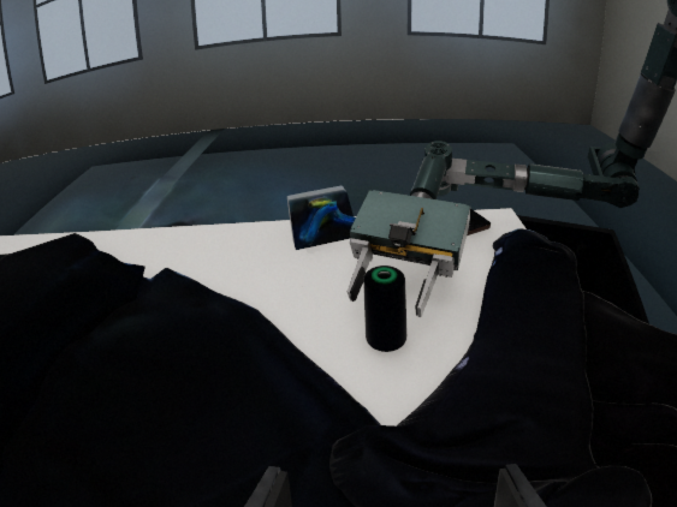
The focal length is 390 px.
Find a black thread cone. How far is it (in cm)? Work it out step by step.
Pixel: (385, 338)
Endpoints: (364, 309), (406, 307)
Span in the image = √((406 − 364)² + (309 − 307)²) = 42 px
Actual span ≈ 5.0 cm
Depth = focal length × actual span ÷ span in the image = 390 × 5.0 ÷ 42 = 46.4 cm
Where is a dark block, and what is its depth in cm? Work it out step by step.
Pixel: (331, 216)
Endpoints: (289, 223), (352, 211)
Span in the image = √((352 − 289)² + (223 − 211)²) = 64 px
Actual span ≈ 11.7 cm
Depth = focal length × actual span ÷ span in the image = 390 × 11.7 ÷ 64 = 71.3 cm
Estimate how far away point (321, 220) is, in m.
0.68
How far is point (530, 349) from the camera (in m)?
0.43
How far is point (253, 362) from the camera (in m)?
0.45
